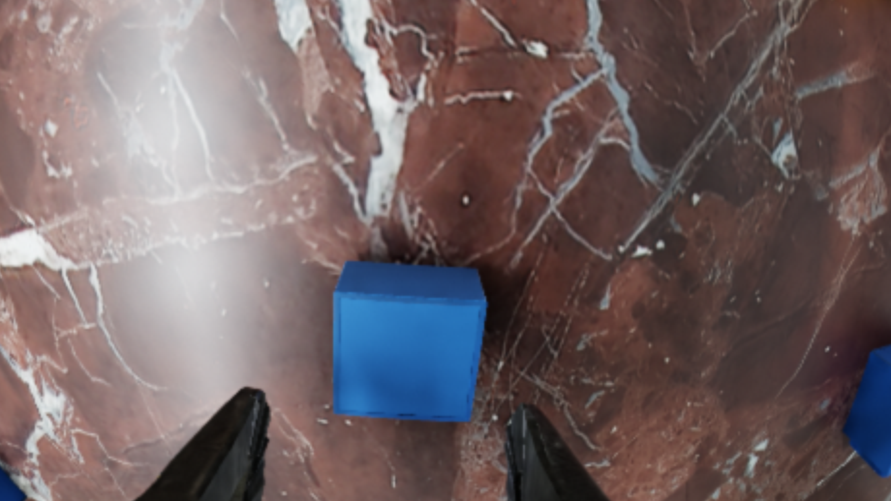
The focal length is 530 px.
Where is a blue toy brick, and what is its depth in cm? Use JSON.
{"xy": [378, 310], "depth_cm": 10.8}
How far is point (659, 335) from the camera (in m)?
0.14
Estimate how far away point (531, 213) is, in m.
0.13
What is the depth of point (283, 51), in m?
0.12
